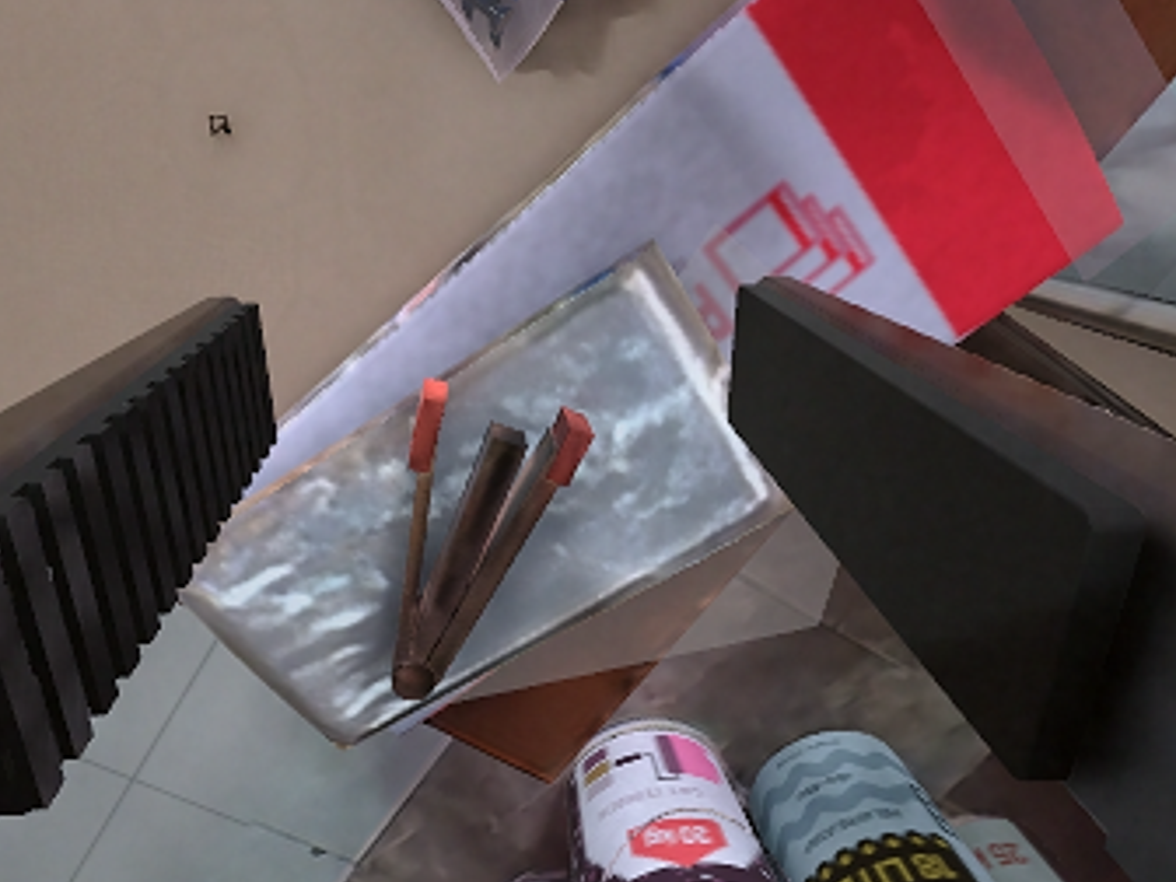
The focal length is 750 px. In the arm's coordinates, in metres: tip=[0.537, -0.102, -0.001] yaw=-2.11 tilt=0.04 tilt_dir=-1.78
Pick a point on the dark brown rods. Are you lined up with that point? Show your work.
Dark brown rods: pixel (428, 656)
Where the gripper would land: (478, 252)
Offset right in the image ≈ -0.019 m
Offset up in the image ≈ -0.108 m
Image right, in the arm's axes = (cos(yaw), sin(yaw)) = (cos(-2.11), sin(-2.11)) = (-0.513, -0.858)
Image up, in the arm's axes = (-sin(yaw), cos(yaw)) = (0.858, -0.513)
Move = offset right × image right + offset up × image up = -0.019 × (-0.513, -0.858) + (-0.108) × (0.858, -0.513) = (-0.083, 0.072) m
Goal = tip + move = (0.537, -0.102) + (-0.083, 0.072) = (0.454, -0.030) m
Distance to move = √((-0.083)² + 0.072²) = 0.110 m
Lined up (within 0.02 m)? 0.110 ≥ 0.02, so no
